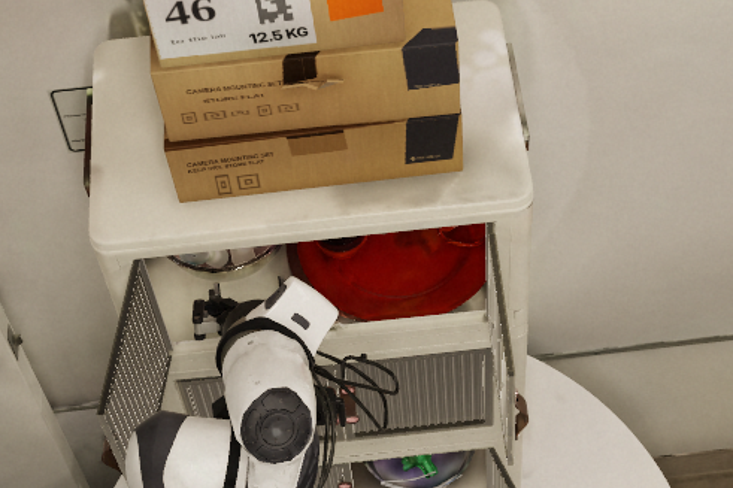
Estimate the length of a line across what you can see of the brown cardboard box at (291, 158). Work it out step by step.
Physical size ≈ 30.6 cm
Edges: (168, 164), (462, 151)
Size in pixels = √((462 - 168)² + (164 - 151)²) = 294 px
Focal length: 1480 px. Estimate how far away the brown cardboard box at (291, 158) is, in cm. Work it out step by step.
Distance from the camera = focal length · physical size / size in pixels = 1480 · 30.6 / 294 = 154.0 cm
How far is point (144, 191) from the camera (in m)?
1.598
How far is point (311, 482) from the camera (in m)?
1.457
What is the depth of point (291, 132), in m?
1.508
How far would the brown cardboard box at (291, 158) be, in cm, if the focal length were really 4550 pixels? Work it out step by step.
Distance from the camera = focal length · physical size / size in pixels = 4550 · 30.6 / 294 = 473.6 cm
